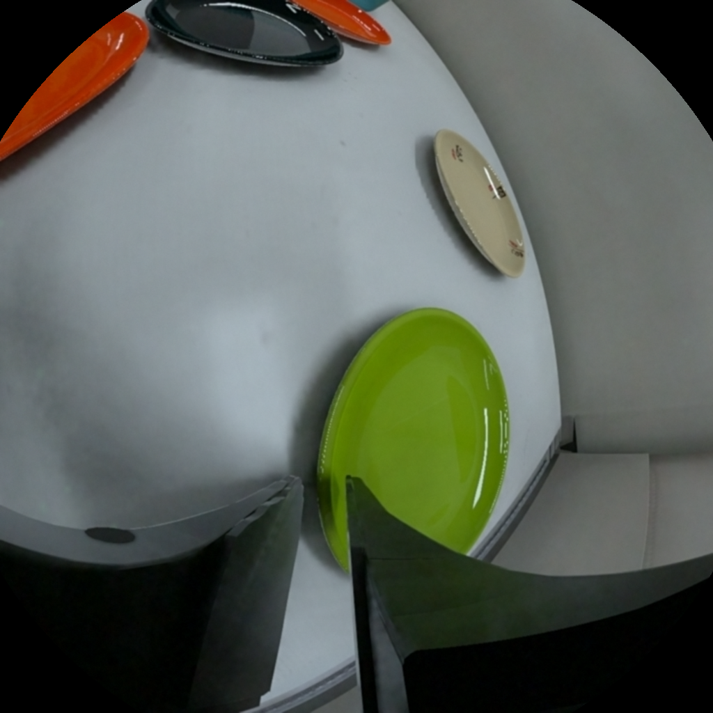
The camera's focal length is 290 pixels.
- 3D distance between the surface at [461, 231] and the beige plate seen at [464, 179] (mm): 64
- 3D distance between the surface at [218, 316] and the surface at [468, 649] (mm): 104
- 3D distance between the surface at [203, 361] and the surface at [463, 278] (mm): 174
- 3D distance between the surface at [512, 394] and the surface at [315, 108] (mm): 262
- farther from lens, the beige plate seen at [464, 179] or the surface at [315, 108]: beige plate seen at [464, 179]
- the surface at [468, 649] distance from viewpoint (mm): 12
